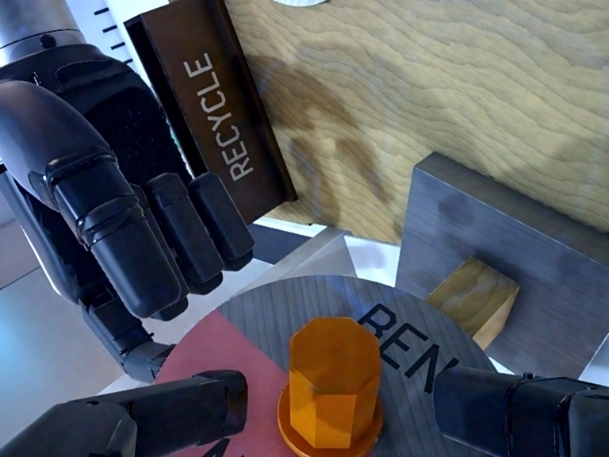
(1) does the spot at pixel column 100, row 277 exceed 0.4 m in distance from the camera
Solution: no
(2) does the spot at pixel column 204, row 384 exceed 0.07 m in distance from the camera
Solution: yes
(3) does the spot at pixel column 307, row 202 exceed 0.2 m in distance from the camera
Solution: yes
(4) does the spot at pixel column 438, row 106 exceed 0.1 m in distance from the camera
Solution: yes
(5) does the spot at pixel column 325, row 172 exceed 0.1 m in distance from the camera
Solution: yes
